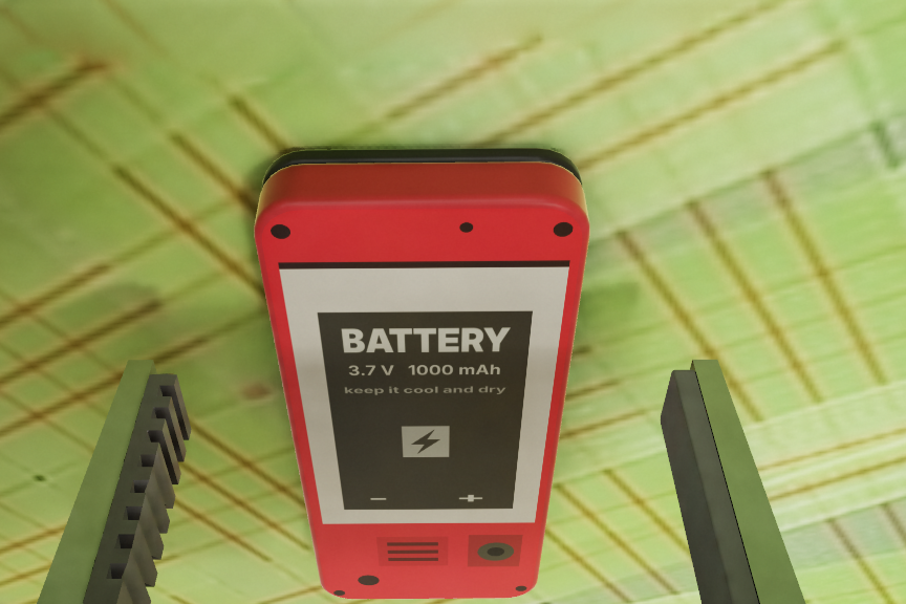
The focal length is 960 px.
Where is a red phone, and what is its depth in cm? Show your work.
Position in the image: (456, 299)
Opposite edges: (280, 373), (569, 373)
Size in the image = 569 - 280 = 289 px
Physical size ≈ 4.5 cm
Distance = focal length × physical size / size in the image = 960 × 4.5 / 289 = 14.9 cm
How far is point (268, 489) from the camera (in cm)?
19.7
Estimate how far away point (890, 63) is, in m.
0.125
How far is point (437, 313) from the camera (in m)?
0.140
